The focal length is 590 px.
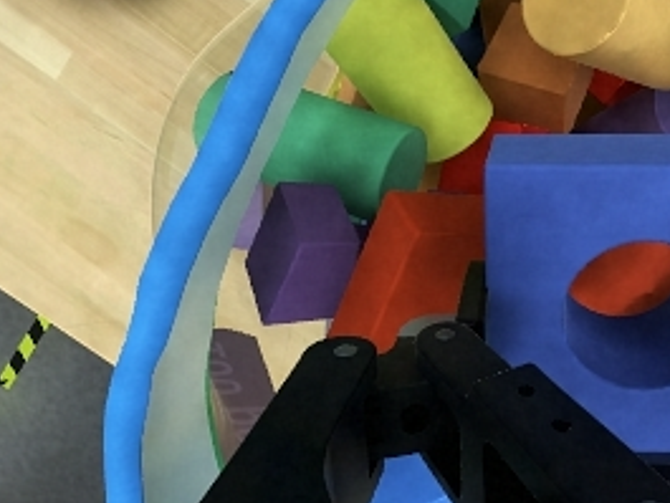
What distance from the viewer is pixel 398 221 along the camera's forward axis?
16.6 cm

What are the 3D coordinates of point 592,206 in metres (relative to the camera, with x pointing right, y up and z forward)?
(0.058, 0.010, 0.122)

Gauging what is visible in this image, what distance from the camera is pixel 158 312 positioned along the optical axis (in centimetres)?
15.4

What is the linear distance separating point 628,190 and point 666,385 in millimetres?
51

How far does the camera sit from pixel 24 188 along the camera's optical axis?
1.695 ft

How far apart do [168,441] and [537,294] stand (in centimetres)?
11.6

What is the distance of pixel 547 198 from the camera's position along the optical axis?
0.124 meters

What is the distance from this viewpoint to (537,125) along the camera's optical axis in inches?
8.98

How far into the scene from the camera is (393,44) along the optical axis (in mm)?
189

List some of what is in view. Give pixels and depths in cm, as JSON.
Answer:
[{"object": "yellow-orange cylinder block", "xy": [603, 11], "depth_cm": 14.9}, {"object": "purple block", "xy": [297, 246], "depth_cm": 17.7}]

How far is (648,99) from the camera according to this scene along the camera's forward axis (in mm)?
214

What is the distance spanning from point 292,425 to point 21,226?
19.01 inches

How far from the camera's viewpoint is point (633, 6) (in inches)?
5.71

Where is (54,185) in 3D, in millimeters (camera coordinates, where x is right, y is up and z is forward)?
(-191, 56, 508)

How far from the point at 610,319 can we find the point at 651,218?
2.16 inches
